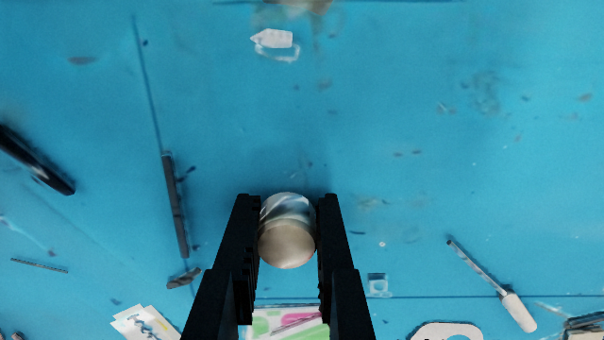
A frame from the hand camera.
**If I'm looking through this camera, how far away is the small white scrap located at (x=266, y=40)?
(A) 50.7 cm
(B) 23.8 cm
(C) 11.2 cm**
C

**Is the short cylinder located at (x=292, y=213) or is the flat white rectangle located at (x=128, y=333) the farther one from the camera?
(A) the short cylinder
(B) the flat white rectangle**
B

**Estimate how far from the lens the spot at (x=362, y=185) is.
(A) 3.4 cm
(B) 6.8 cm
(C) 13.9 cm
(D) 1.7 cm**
C

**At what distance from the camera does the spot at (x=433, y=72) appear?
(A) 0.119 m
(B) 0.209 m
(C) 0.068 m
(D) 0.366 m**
A

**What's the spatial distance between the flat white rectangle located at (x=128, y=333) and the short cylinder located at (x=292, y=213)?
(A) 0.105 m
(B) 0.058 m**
A

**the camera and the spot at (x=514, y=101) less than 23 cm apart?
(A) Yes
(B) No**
A

